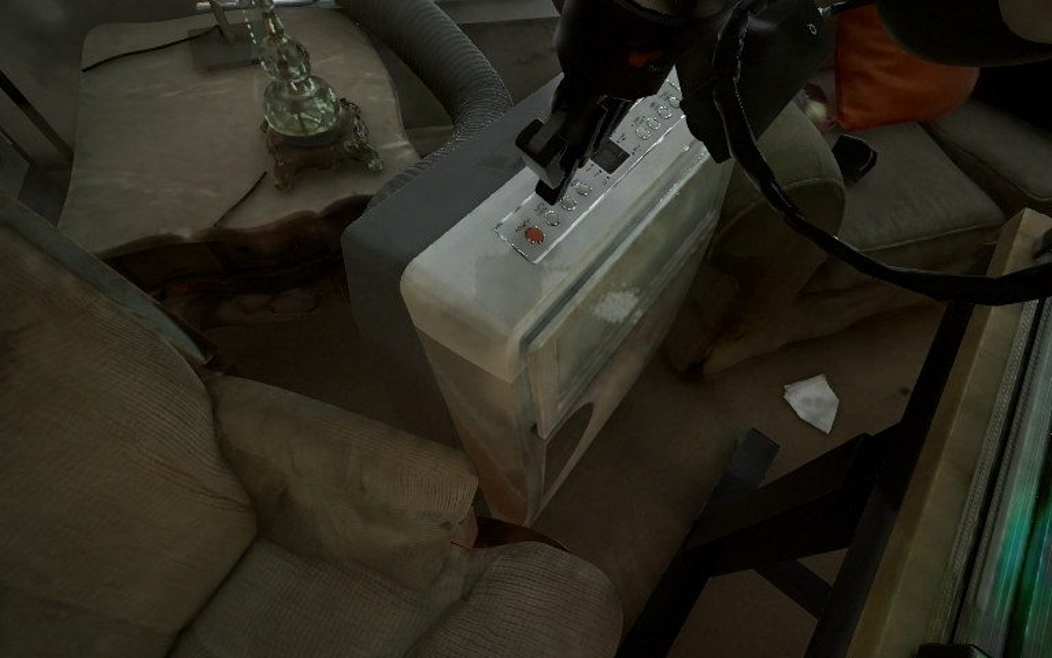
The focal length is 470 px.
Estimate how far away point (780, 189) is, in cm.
20.0
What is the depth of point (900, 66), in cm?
106.3
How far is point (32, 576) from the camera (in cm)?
44.6
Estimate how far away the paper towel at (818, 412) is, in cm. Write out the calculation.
Actual size ≈ 14.2 cm
Opposite edges: (801, 381), (829, 431)
Size in pixels = sqrt((829 - 801)^2 + (431 - 381)^2) = 57 px
Distance = focal length * actual size / size in pixels = 470 * 14.2 / 57 = 117.1 cm
